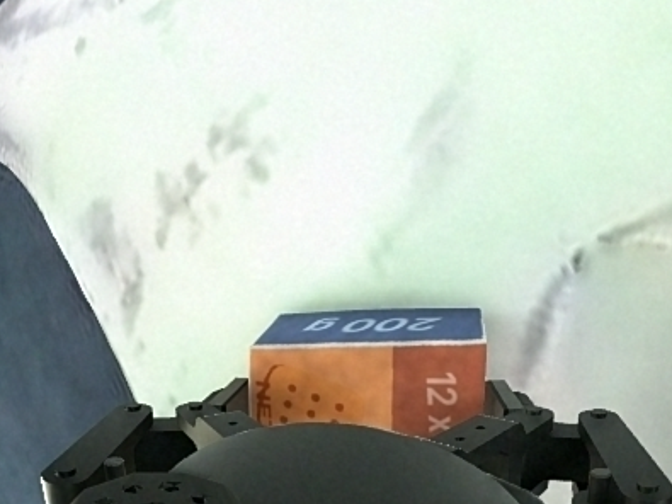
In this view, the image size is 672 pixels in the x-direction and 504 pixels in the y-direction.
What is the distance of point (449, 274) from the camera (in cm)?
21.5

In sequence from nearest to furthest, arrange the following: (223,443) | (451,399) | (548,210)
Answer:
(223,443) → (451,399) → (548,210)

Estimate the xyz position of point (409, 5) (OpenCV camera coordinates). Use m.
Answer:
(0.029, -0.102, 0.209)

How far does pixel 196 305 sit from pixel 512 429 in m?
0.163

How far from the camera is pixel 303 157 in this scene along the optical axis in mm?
226

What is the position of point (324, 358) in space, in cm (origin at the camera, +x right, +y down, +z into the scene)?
(-0.4, 3.6, 18.1)

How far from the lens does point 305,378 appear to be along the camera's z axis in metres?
0.183

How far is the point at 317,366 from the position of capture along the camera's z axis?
0.182 metres

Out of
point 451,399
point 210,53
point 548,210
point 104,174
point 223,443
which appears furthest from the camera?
point 104,174

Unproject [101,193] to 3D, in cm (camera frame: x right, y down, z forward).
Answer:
(-11.9, -2.8, 25.6)

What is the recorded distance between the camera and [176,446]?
5.94 inches

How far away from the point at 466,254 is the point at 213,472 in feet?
0.542

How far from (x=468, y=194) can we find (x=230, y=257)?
0.107 meters

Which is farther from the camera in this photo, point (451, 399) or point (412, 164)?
point (412, 164)

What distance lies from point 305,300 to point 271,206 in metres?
0.042

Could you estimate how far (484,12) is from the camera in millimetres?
201

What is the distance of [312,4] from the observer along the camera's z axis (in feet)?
0.720

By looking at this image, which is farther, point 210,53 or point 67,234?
point 67,234

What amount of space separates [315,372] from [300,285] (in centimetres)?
5.7

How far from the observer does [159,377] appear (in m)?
0.256

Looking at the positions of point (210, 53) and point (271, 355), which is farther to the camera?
point (210, 53)

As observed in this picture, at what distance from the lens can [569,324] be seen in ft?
0.668

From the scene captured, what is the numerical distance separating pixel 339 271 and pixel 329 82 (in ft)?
0.260
